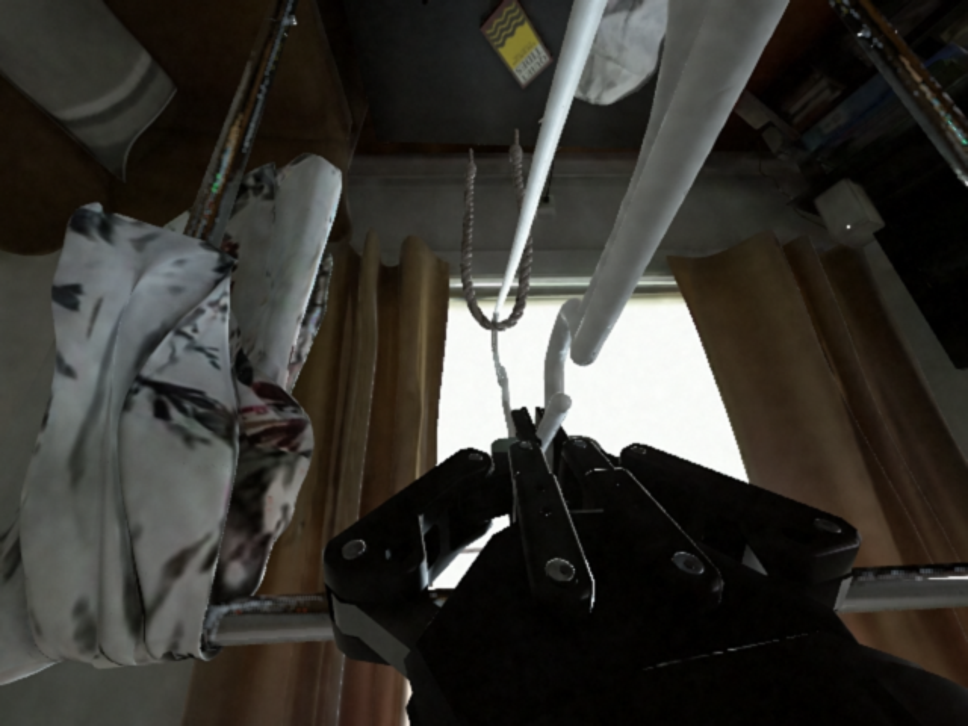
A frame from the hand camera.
Compute the distance along the gripper's forward axis from the finger tips to the grey rope at <477, 315>. A rough figure will do. Answer in a sentence. Answer: In the pointing direction, the distance still to close between the jaws and the grey rope at <477, 315> is 8 in.
Robot, how far are your fingertips from the floral white cloth at <236, 354>? A rough figure will do. Answer in a sentence. Answer: The gap from the gripper tips to the floral white cloth at <236, 354> is around 8 in.
How far are the pincers' tips from the clothes rack at <232, 167>? A rough figure will do. Answer in a sentence. Answer: Distance from the claw tips to the clothes rack at <232, 167> is estimated at 13 in.
Should you shift left or right to be lined up with the grey rope at <477, 315>? Answer in a sentence. Answer: To center on the grey rope at <477, 315>, the arm must translate left.
